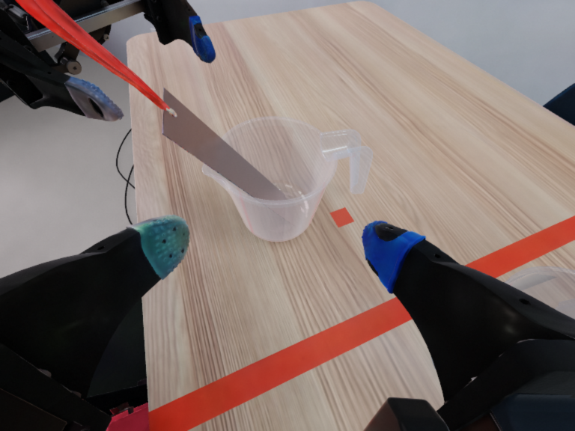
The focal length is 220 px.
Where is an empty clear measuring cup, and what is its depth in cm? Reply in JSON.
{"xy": [284, 154], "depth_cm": 22.1}
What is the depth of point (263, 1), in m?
0.949
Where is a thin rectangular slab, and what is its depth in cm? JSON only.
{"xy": [240, 173], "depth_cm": 16.9}
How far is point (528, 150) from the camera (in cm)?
29.8
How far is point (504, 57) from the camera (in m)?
0.747
